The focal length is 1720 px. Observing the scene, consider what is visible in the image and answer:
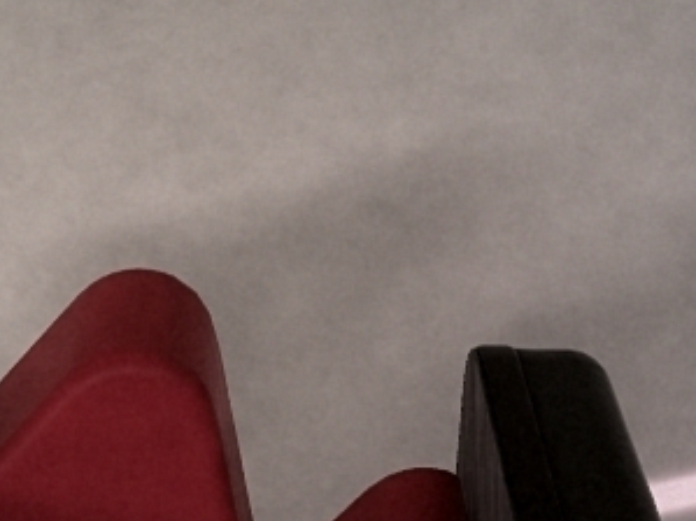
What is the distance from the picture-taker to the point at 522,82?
111 mm

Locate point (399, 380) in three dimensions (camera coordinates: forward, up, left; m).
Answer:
(0.122, -0.008, -0.004)

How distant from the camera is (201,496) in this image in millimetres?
75

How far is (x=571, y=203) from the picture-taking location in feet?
0.379

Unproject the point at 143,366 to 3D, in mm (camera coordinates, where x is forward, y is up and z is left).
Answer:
(72, -4, 9)

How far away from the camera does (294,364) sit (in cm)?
12.1

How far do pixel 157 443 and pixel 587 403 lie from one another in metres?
0.019

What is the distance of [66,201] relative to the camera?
11.3cm

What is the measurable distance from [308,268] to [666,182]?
0.080 ft

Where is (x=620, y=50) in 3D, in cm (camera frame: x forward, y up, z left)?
(11.0, 1.3, -1.7)

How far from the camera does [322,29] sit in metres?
0.108

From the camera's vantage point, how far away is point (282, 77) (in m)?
0.109

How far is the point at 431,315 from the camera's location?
0.119 metres

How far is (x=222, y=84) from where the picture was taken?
0.109 meters
